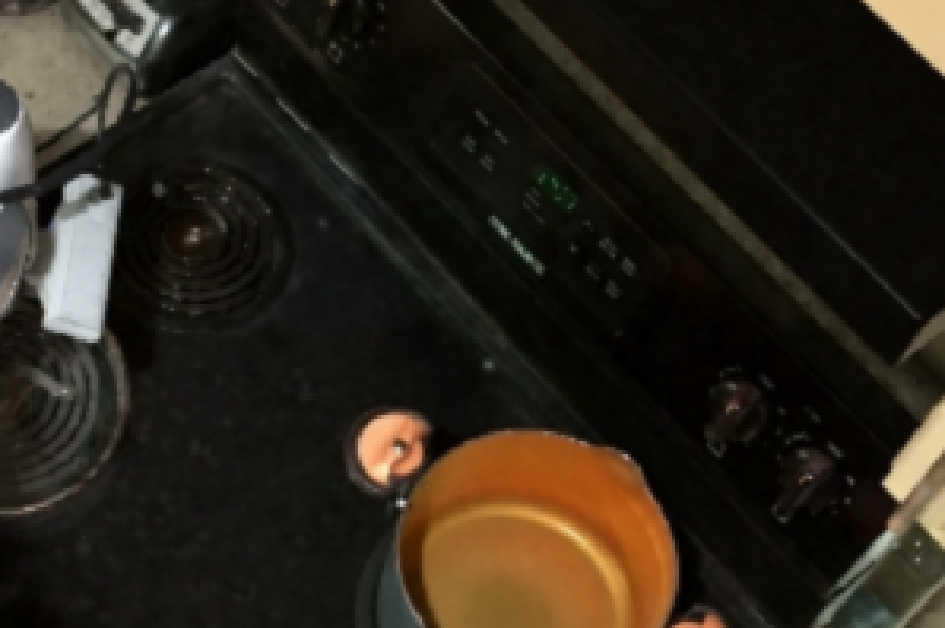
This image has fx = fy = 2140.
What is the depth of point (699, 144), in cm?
103.5
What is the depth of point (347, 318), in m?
1.921
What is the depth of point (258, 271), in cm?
192.3
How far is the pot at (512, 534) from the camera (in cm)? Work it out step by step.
True size ≈ 23.9 cm
Opposite edges: (377, 593), (668, 522)
Size in pixels = sqrt((668 - 377)^2 + (593 - 522)^2) = 300 px
Distance from the camera = focal length * true size / size in pixels = 2140 * 23.9 / 300 = 170.5 cm
